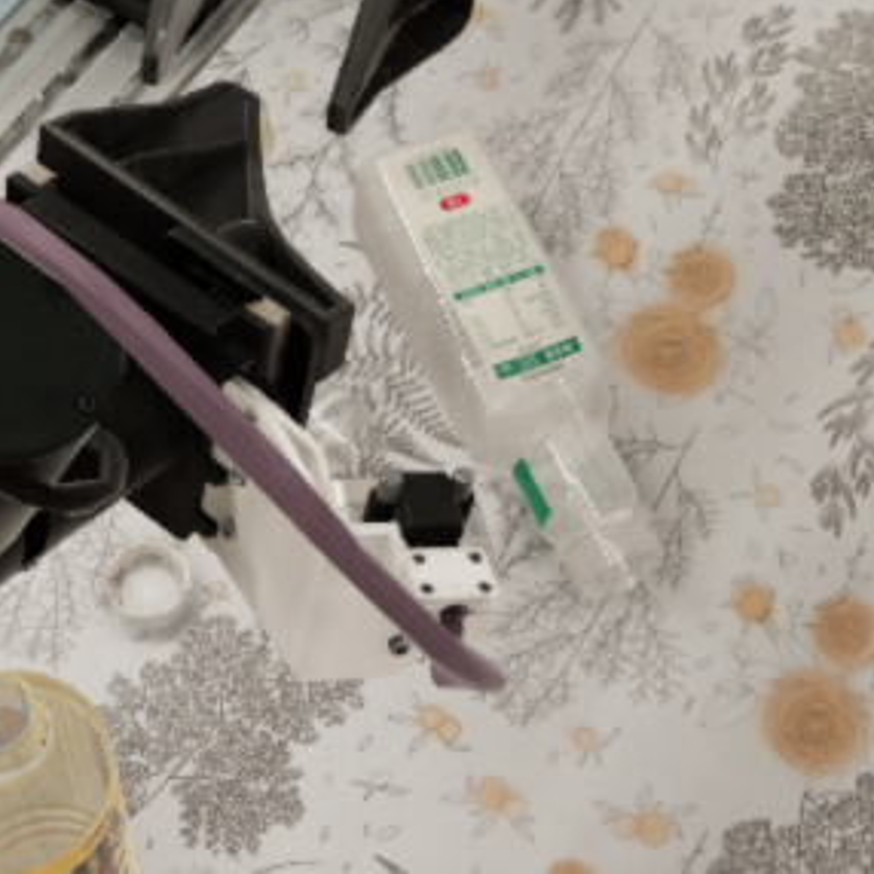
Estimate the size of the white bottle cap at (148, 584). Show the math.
Actual size ≈ 3.6 cm
Edge pixels: (148, 541), (148, 628)
Size in the image = 628 - 541 = 87 px
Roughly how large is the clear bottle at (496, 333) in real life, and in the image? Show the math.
Actual size ≈ 20.4 cm
Edge pixels: (398, 147), (629, 586)
Size in the image = sqrt((629 - 398)^2 + (586 - 147)^2) = 496 px
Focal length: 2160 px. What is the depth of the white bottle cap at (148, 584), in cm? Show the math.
Distance from the camera = focal length * actual size / size in the image = 2160 * 3.6 / 87 = 89.4 cm
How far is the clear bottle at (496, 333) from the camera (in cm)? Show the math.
Distance from the camera = focal length * actual size / size in the image = 2160 * 20.4 / 496 = 88.8 cm
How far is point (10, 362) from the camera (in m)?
0.43
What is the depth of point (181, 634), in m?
0.84
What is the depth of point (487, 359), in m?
0.85
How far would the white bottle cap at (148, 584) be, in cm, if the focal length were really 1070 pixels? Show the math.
Distance from the camera = focal length * actual size / size in the image = 1070 * 3.6 / 87 = 44.3 cm
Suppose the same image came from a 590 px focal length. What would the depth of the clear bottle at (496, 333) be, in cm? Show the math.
Distance from the camera = focal length * actual size / size in the image = 590 * 20.4 / 496 = 24.3 cm
